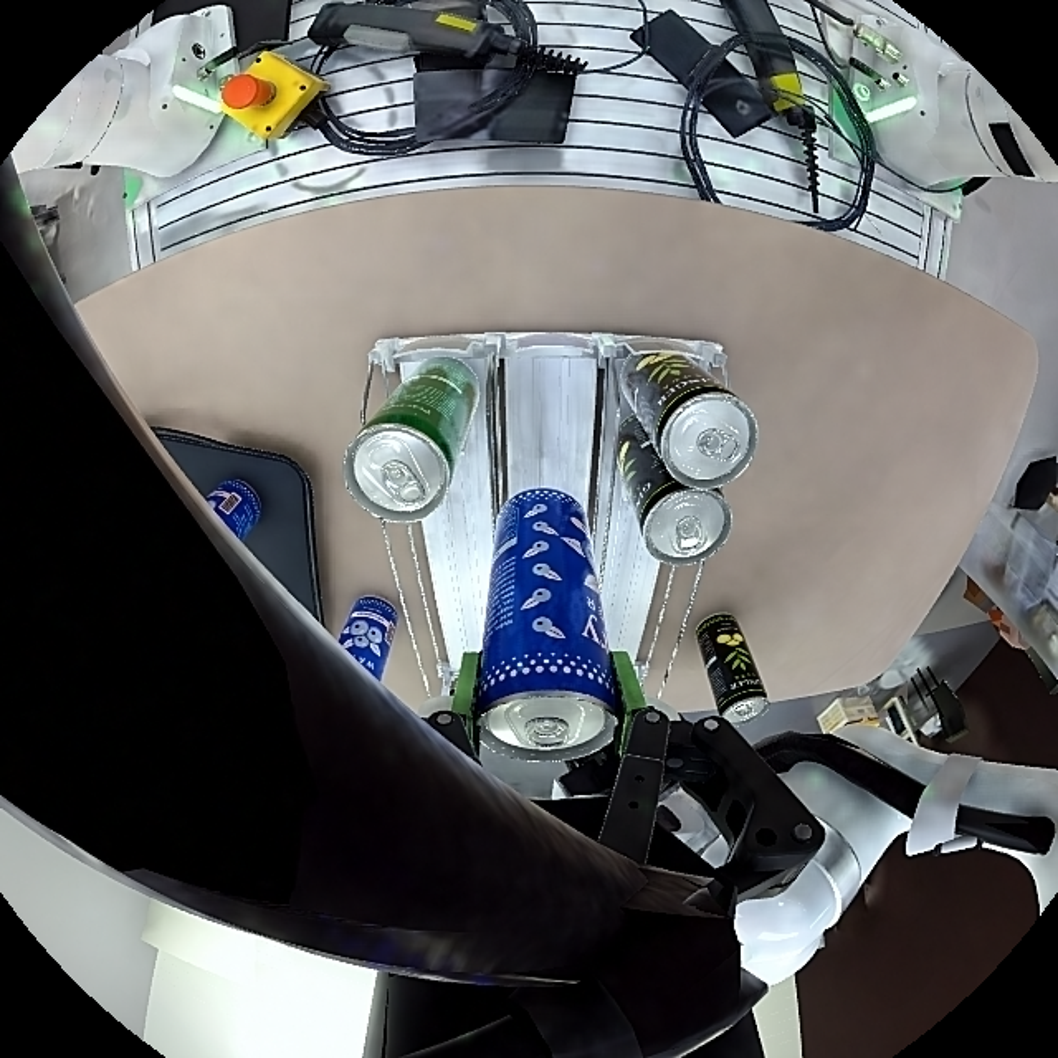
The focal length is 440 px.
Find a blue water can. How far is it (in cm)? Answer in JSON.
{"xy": [539, 638], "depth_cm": 15.1}
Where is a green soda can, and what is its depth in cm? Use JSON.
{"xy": [419, 415], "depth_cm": 19.4}
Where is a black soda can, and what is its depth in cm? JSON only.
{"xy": [731, 685], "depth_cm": 37.4}
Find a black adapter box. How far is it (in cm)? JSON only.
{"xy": [544, 118], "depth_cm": 27.9}
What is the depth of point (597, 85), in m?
0.26
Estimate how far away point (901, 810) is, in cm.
13.9
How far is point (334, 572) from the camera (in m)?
0.42
